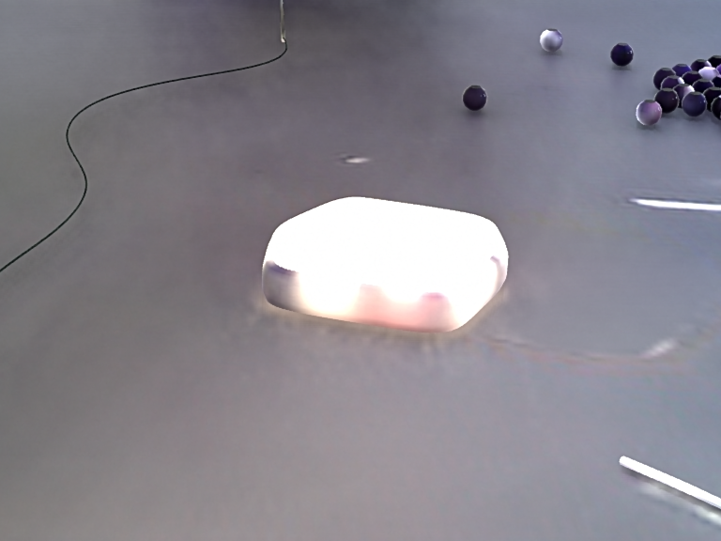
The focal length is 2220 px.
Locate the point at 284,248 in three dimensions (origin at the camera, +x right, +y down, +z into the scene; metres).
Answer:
(-0.014, -0.004, 0.405)

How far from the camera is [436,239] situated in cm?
41.3

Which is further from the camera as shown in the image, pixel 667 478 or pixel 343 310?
pixel 343 310

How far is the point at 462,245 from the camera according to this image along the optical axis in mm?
411

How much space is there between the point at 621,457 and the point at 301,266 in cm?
8.0

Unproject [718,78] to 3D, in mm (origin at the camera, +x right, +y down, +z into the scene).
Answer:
(87, -47, 538)

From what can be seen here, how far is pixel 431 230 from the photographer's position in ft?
1.372

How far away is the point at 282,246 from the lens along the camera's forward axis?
0.406 metres

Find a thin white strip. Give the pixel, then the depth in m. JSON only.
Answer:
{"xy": [692, 489], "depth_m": 0.335}

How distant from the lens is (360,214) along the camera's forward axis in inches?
16.72

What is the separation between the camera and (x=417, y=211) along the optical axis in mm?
428

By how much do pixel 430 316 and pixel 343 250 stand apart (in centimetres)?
2.7

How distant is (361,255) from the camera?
1.324 feet

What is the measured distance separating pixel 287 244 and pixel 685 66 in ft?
0.570

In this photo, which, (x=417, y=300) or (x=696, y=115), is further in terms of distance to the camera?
(x=696, y=115)

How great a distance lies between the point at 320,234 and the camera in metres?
0.413

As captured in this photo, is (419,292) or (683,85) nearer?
(419,292)
